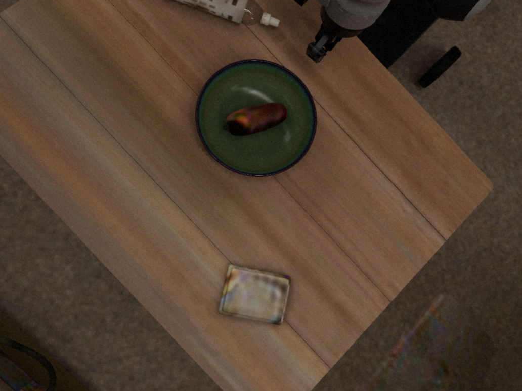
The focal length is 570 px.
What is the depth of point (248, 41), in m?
1.029
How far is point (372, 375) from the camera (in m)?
1.410
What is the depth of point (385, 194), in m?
1.032
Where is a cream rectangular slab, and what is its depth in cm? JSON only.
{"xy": [249, 289], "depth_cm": 92.4}
